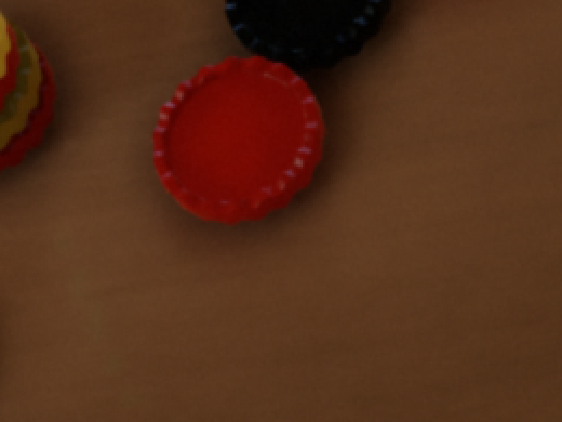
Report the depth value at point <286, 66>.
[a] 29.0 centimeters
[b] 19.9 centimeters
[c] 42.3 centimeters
[c]

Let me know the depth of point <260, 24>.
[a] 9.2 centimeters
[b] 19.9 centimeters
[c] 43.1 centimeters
[c]

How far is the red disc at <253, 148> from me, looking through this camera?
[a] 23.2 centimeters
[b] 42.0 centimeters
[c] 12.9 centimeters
[b]

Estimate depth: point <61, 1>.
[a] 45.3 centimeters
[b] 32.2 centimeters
[a]

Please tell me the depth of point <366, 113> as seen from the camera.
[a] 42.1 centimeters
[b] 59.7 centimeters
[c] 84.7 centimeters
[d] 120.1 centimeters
[a]

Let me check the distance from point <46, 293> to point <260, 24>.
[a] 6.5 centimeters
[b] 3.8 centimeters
[a]

